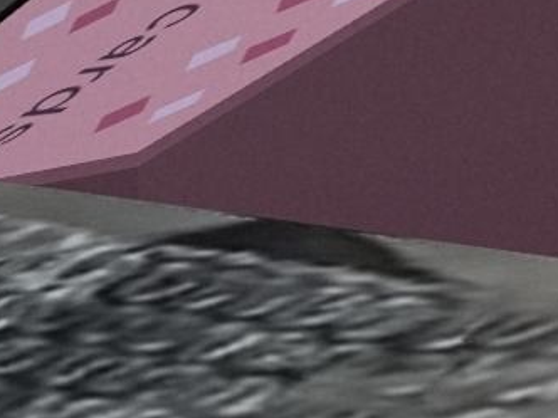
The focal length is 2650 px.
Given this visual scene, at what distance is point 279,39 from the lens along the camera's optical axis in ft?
1.965

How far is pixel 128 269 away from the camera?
40.8 cm

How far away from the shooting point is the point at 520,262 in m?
0.397

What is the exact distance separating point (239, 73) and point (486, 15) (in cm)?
6.2

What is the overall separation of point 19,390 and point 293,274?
0.150 ft

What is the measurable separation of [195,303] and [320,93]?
0.206 m

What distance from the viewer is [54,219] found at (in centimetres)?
42.4

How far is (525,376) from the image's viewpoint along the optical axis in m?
0.375

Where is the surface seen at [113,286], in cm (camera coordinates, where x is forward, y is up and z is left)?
(40.5, -1.2, 2.5)

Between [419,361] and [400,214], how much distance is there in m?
0.257

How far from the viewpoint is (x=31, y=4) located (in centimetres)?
67.1

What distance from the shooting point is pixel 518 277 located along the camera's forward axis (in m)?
0.394

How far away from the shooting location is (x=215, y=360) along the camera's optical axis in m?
0.388

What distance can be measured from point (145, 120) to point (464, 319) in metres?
0.216

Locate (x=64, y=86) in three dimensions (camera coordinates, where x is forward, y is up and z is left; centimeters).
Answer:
(62.6, 2.9, 5.1)

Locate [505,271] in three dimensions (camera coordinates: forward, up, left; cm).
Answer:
(39.6, -0.9, -3.4)

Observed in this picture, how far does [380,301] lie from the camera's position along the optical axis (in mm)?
394

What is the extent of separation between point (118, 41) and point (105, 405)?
26.0 cm
